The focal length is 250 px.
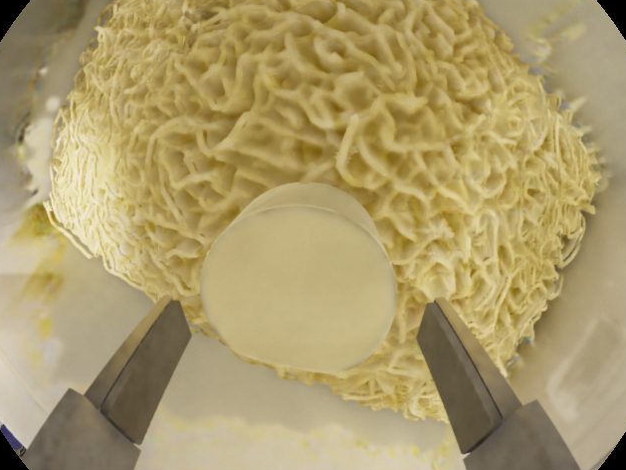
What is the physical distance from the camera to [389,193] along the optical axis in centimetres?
11.3

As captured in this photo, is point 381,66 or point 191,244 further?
point 191,244

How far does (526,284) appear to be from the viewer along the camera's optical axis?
0.438 ft

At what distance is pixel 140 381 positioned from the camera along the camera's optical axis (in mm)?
49

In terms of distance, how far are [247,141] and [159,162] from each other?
0.050 metres

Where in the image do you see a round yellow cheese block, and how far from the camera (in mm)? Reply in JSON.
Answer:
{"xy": [256, 287], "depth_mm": 84}

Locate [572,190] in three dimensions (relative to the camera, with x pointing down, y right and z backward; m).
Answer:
(-0.034, 0.199, -0.119)

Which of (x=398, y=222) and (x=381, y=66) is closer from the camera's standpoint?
(x=381, y=66)

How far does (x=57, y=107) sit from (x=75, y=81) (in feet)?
0.074

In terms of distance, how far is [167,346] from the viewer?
6.6 cm

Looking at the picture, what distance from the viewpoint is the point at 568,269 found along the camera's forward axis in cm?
12.6

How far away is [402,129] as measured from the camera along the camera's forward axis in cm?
10.8

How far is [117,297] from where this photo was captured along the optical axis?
0.407ft

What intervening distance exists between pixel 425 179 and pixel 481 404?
0.103 metres

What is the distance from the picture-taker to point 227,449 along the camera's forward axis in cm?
8.7

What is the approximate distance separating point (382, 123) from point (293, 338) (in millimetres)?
93

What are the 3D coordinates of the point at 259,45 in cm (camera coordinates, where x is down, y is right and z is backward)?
(-9.0, -2.6, -9.5)

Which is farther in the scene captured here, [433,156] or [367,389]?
[367,389]
